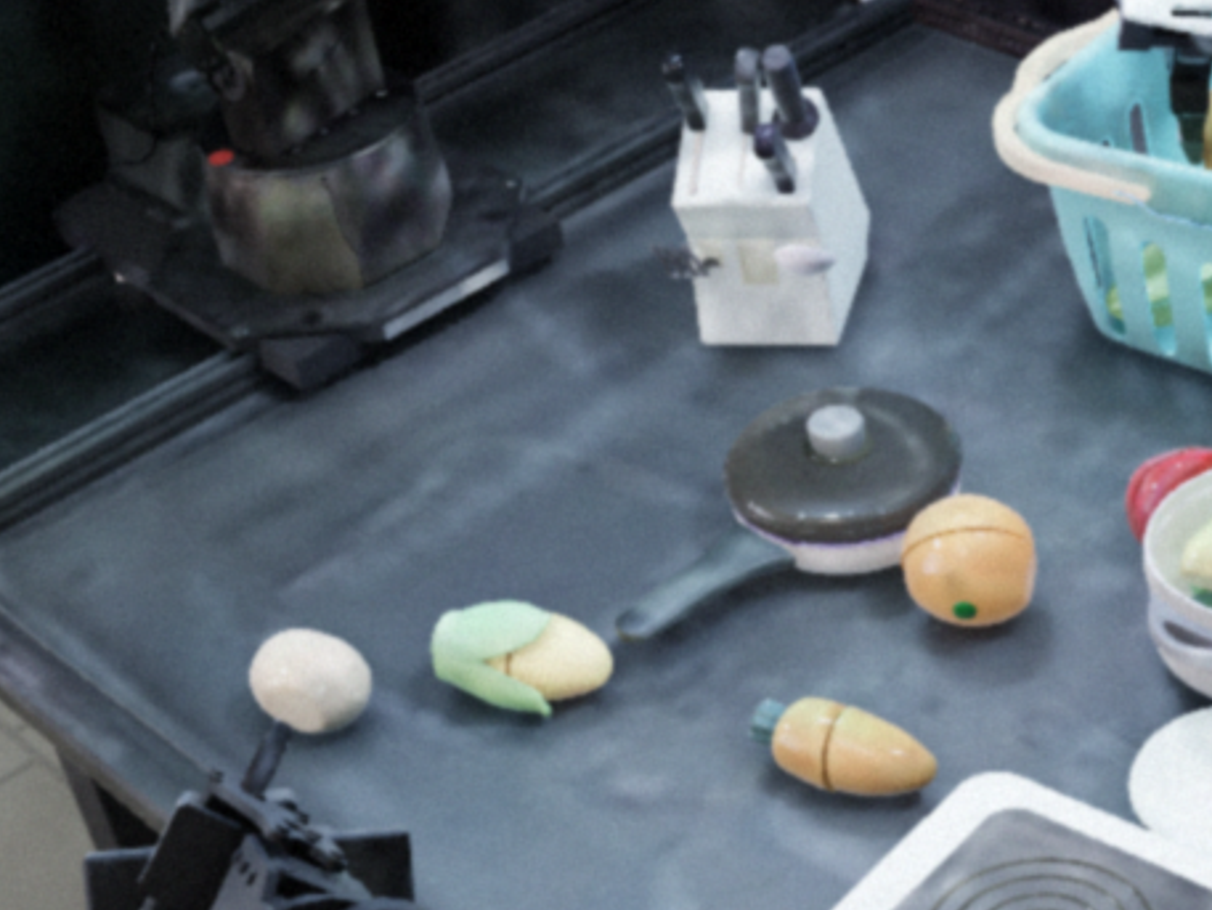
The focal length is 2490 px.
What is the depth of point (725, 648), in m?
1.154
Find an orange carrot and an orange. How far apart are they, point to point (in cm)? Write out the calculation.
Orange carrot: pixel (897, 762), depth ≈ 104.3 cm
Orange: pixel (942, 547), depth ≈ 110.4 cm
Difference across the image ≈ 9.9 cm
Depth difference = 110.4 − 104.3 = 6.1 cm
Total distance = √(difference across the image² + depth difference²) = √(9.9² + 6.1²) = 11.6 cm
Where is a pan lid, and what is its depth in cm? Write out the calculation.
Location: (879, 481)
Opposite edges: (724, 464), (962, 464)
Size in the image = 962 − 724 = 238 px
Physical size ≈ 11.3 cm
Distance = focal length × physical size ÷ size in the image = 2490 × 11.3 ÷ 238 = 118.2 cm
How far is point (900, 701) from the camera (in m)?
1.112
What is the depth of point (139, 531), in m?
1.281
